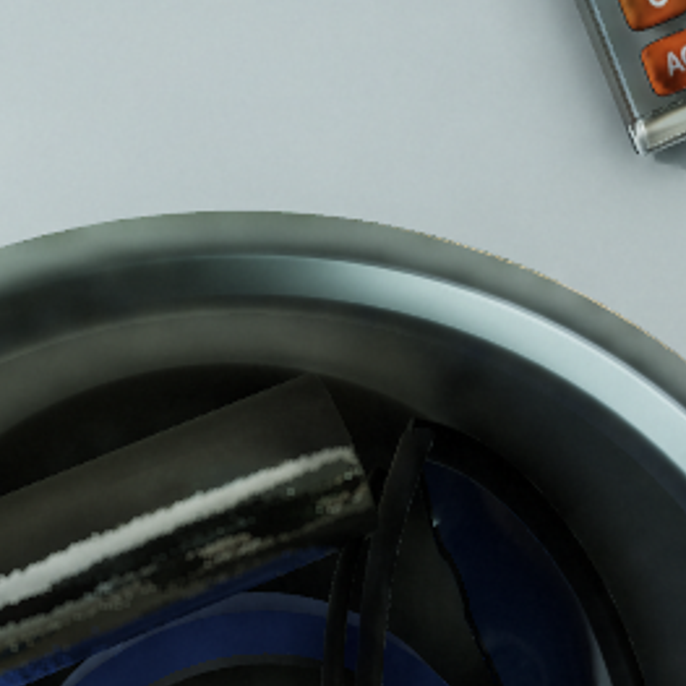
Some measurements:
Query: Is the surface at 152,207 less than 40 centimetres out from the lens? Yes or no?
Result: yes
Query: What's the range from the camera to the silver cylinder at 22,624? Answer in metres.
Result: 0.191 metres
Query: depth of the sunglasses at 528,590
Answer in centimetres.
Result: 21.9 centimetres
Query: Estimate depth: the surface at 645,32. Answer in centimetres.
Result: 24.5 centimetres
